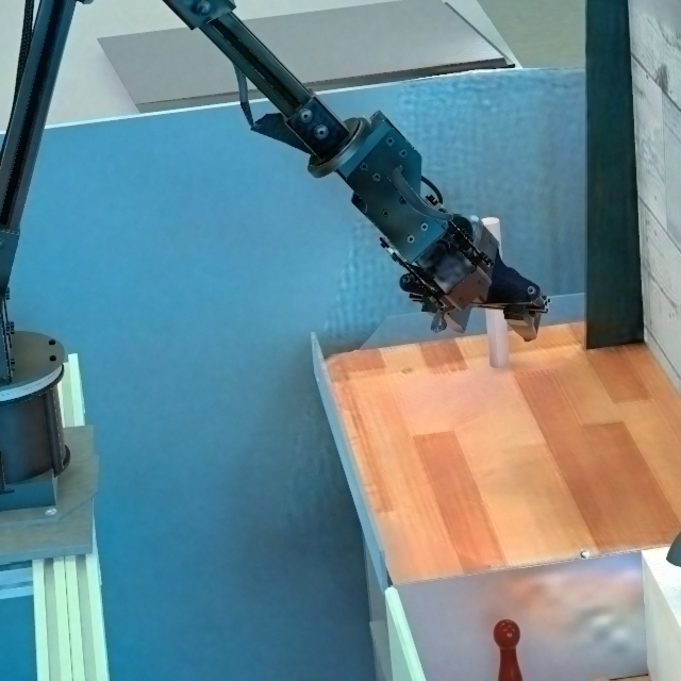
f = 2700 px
The depth of the point at 359,30 is 2.3 m.
Out of the dark red wooden pin near 507,633 and the pale cylindrical rod near 499,337, the one further from the camera is the pale cylindrical rod.
Comparing how far the point at 561,354 and the point at 71,647 are from the camera, the farther is the point at 561,354.
In this image, the depth of the point at 190,92 is roughly 2.2 m.
Judging by eye, the point at 675,239 is 1.9 m from the camera.
